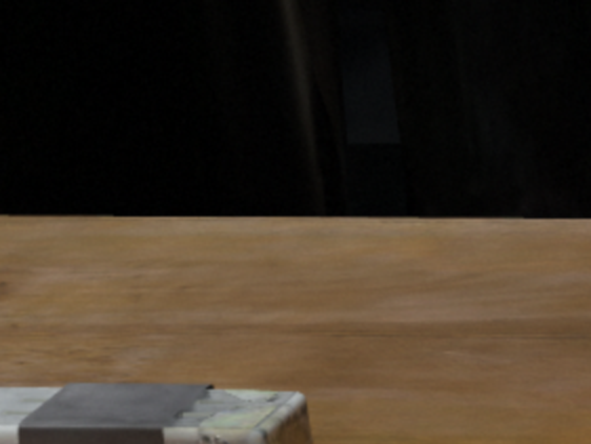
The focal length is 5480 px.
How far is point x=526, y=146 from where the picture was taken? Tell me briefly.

Close to 195cm.

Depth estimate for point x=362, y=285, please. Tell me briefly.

It's about 187cm away.

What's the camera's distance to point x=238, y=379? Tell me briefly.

177cm.

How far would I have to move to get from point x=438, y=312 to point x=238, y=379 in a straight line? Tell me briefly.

Roughly 9cm in a straight line.

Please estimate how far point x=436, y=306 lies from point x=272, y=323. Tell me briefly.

Around 6cm.

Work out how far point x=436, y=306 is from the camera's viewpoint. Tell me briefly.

Depth: 184cm.

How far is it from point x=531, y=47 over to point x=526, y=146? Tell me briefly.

4cm or so.

